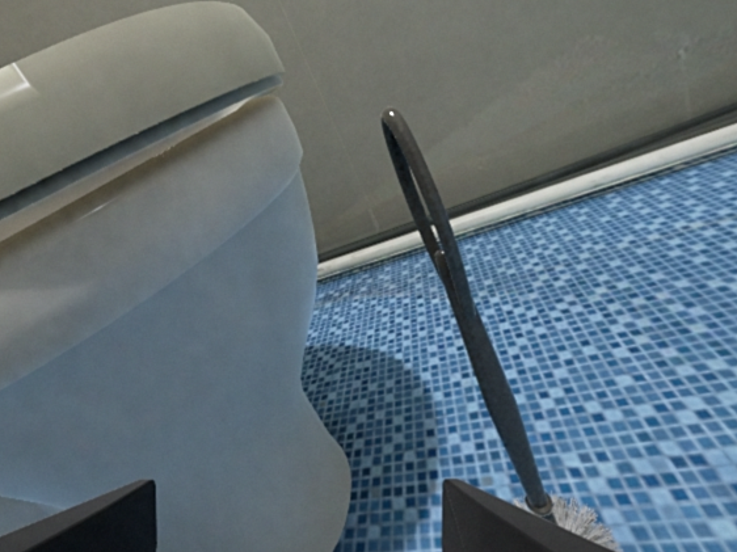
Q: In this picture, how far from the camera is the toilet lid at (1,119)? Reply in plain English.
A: From where the picture was taken, the toilet lid at (1,119) is about 11.9 cm away.
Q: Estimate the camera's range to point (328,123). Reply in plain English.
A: Point (328,123) sits 86.9 cm from the camera.
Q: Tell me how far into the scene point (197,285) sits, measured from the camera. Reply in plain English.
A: The distance between the camera and point (197,285) comes out to 19.4 cm.
